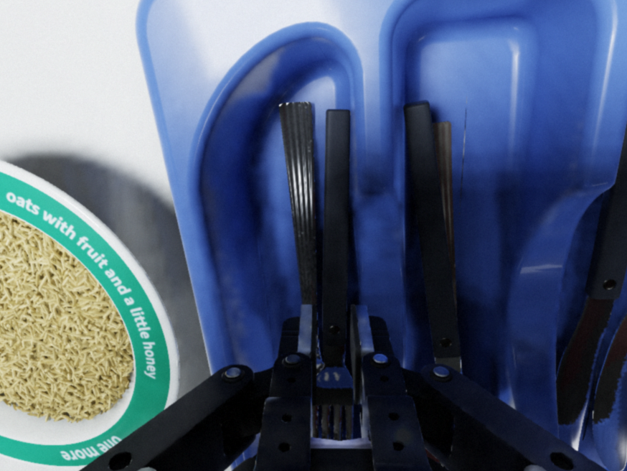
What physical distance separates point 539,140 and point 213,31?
11.8 centimetres

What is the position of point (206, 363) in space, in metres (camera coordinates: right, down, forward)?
(-0.061, 0.073, 0.243)

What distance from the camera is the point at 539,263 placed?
17.6cm

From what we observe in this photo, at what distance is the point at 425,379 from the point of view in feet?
0.42

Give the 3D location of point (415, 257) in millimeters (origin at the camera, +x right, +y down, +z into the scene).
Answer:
(47, 10, 194)

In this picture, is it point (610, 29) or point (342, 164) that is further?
point (342, 164)

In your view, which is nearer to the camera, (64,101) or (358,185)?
(358,185)

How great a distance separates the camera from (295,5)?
12.1cm

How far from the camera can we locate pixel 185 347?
241mm

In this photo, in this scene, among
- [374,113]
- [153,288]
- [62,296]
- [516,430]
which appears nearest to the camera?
[516,430]

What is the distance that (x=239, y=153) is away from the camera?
17.5cm

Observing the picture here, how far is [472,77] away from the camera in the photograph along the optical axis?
0.16 m

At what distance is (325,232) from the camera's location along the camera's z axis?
0.607 ft

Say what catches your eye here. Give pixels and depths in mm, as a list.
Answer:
- rice (10, 280): 198 mm
- fork (334, 213): 182 mm
- black-handled spoon (433, 227): 166 mm

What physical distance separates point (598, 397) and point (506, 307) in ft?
0.23

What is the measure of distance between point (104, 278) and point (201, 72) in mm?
91

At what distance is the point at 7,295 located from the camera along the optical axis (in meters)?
0.20

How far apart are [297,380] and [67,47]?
0.17 m
